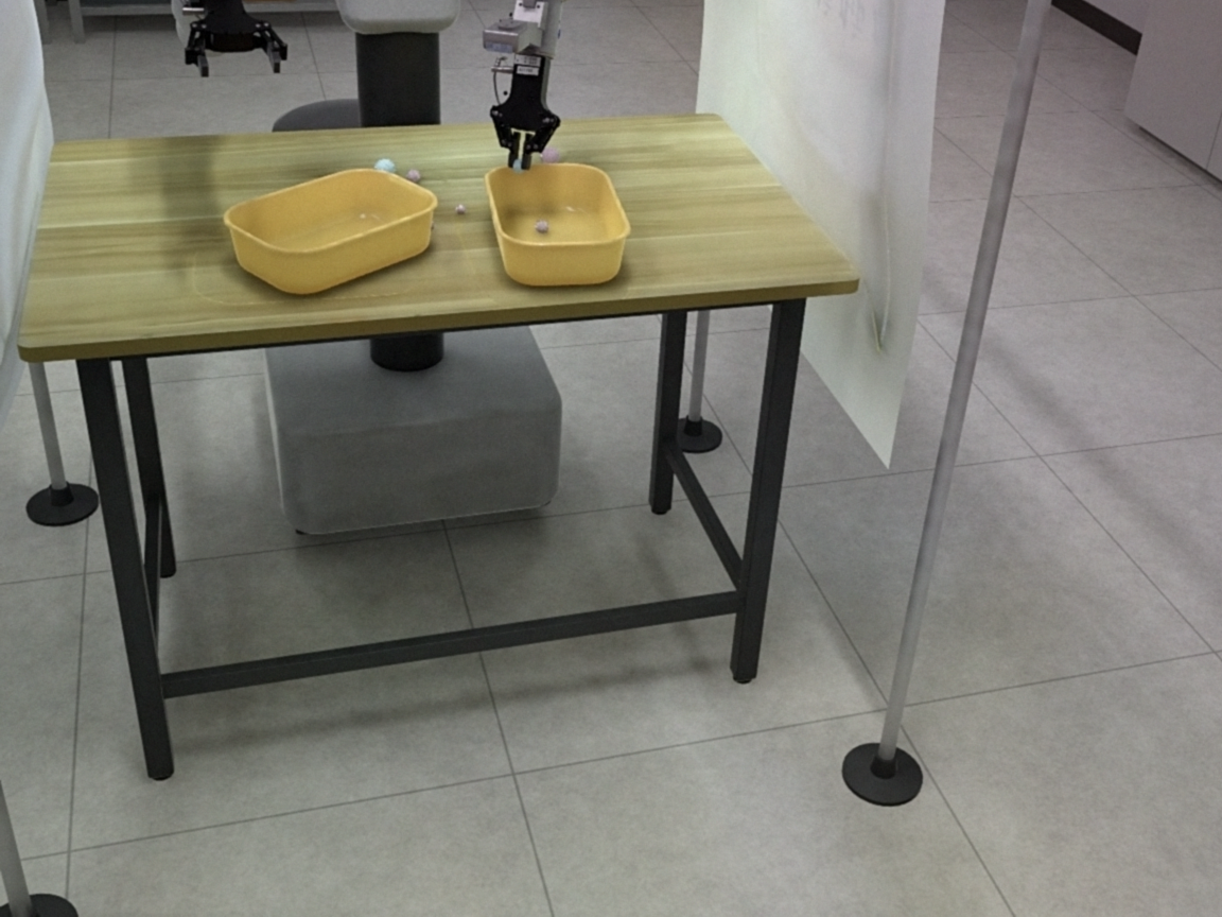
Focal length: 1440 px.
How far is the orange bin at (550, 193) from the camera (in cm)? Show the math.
Real size ~ 16.8 cm
Opposite edges: (494, 226), (627, 221)
Size in pixels = sqrt((627 - 494)**2 + (226 - 221)**2) = 133 px
Distance from the camera = focal length * real size / size in pixels = 1440 * 16.8 / 133 = 181.9 cm
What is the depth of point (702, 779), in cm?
211.1
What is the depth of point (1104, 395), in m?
3.14
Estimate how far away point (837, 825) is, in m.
2.06
